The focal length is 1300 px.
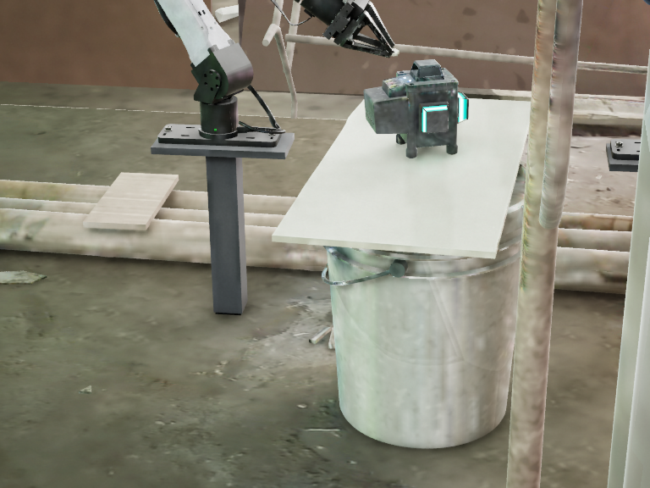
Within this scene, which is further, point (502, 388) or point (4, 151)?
point (4, 151)

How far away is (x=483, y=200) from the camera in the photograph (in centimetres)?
174.9

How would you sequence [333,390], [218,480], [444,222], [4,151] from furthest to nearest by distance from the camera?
1. [4,151]
2. [333,390]
3. [218,480]
4. [444,222]

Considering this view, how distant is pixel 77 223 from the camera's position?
8.085ft

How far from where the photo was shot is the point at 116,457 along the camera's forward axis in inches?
73.89

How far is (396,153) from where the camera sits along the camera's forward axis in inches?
75.59

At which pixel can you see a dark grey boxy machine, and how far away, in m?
(433,92), 1.867 m

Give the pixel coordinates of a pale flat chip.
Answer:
(19,280)

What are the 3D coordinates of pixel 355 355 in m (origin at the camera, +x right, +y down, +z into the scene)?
(0.043, 0.160, 1.871)

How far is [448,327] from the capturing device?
179.2 cm

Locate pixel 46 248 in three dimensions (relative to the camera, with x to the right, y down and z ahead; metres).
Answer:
(-0.533, 0.009, 2.487)

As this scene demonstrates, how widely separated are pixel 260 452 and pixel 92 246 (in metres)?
0.735

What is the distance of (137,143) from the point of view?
10.059 ft

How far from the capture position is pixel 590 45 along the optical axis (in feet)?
10.641

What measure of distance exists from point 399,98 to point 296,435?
1.691 ft

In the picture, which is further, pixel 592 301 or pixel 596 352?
pixel 592 301

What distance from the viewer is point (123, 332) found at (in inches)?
87.42

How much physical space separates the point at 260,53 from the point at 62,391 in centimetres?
152.7

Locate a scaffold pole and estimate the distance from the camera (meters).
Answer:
(533, 304), 1.590 meters

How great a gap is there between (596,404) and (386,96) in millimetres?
574
